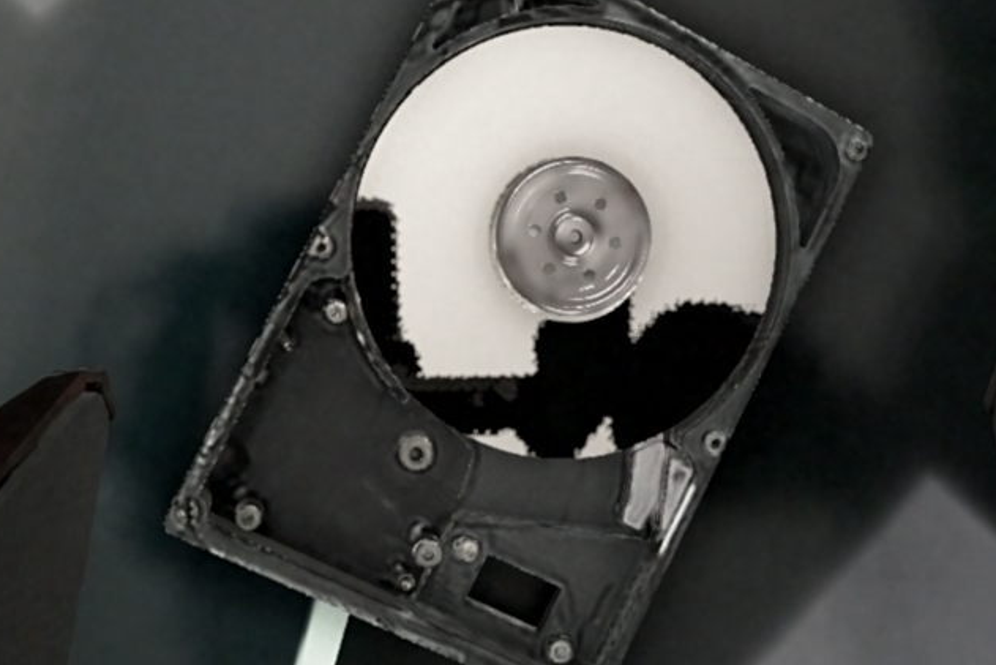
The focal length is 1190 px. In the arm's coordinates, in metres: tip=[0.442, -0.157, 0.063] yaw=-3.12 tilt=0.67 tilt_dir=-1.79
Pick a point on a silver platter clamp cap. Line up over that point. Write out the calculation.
Silver platter clamp cap: at (562, 242)
Going straight down, the gripper lands at: (472, 313)
Error right in the picture: about 0.013 m
Error up in the picture: about 0.011 m
Picture right, in the arm's axes = (cos(yaw), sin(yaw)) = (cos(-3.12), sin(-3.12)) = (-1.000, -0.022)
Picture up, in the arm's axes = (-sin(yaw), cos(yaw)) = (0.022, -1.000)
Move = error right * picture right + error up * picture up = 0.013 * (-1.000, -0.022) + 0.011 * (0.022, -1.000) = (-0.013, -0.011) m
Goal = tip + move = (0.442, -0.157) + (-0.013, -0.011) = (0.429, -0.168) m
Distance to move = sqrt((-0.013)^2 + (-0.011)^2) = 0.017 m
Already lined up (within 0.02 m)? 0.017 < 0.02, so yes
